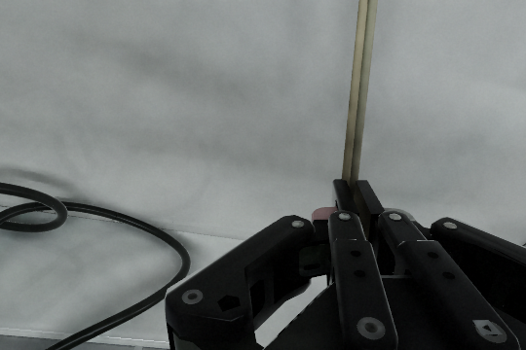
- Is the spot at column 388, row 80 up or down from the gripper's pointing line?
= up
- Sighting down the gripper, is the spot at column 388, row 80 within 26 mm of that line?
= No.
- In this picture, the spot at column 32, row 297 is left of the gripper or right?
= left
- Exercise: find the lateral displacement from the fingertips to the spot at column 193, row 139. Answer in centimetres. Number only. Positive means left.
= +10.4
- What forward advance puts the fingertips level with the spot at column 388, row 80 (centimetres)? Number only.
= 7.6
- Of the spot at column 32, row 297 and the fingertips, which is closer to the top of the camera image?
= The fingertips.
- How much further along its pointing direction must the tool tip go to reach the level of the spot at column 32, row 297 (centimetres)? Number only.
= 5.0
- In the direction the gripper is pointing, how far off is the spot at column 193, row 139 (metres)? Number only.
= 0.093
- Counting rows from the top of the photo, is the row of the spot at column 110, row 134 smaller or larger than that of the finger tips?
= Smaller.
